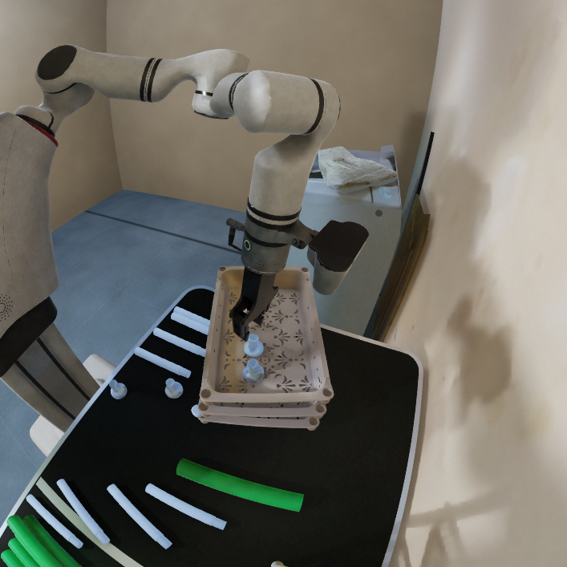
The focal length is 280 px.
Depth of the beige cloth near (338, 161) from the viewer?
1010 mm
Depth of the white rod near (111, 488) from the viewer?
306 mm
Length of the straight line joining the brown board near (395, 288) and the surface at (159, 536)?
1263 mm
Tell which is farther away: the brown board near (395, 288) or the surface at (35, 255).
the brown board near (395, 288)
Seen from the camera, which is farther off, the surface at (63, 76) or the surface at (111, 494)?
the surface at (111, 494)
